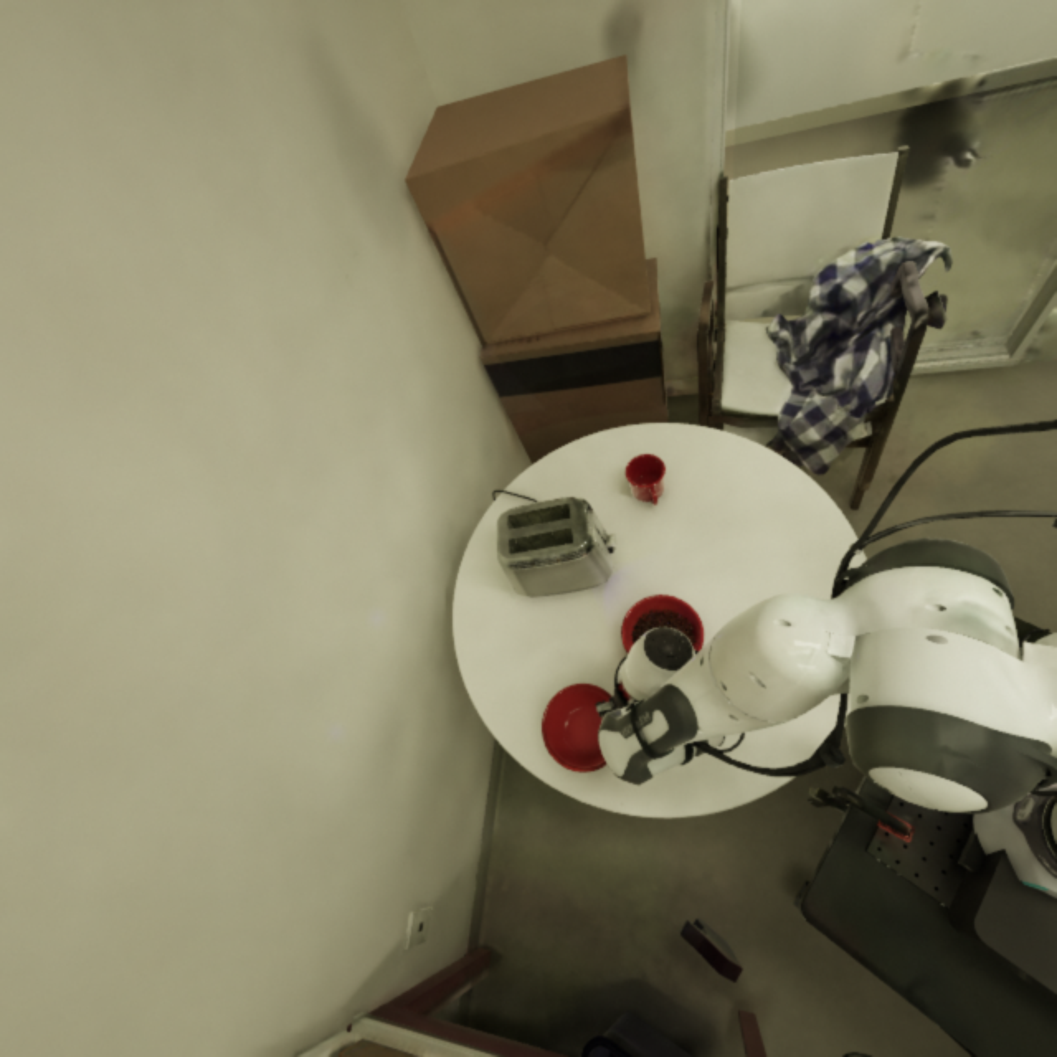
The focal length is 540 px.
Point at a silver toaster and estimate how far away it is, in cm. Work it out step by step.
Pixel: (552, 567)
Endpoints: (497, 556), (615, 537)
Size in pixels = √((615 − 497)² + (556 − 537)²) = 120 px
True size ≈ 27.0 cm
Distance from the camera = focal length × true size ÷ size in pixels = 540 × 27.0 ÷ 120 = 121.5 cm
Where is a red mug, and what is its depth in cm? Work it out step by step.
Pixel: (648, 471)
Endpoints: (645, 454), (645, 501)
Size in pixels = 501 − 454 = 47 px
True size ≈ 11.2 cm
Distance from the camera = focal length × true size ÷ size in pixels = 540 × 11.2 ÷ 47 = 128.7 cm
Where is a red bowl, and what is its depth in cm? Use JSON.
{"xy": [628, 623], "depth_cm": 112.9}
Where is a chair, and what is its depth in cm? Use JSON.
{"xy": [820, 199], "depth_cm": 148.3}
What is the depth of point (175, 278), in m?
0.709
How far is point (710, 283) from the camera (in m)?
1.566
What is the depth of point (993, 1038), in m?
0.693
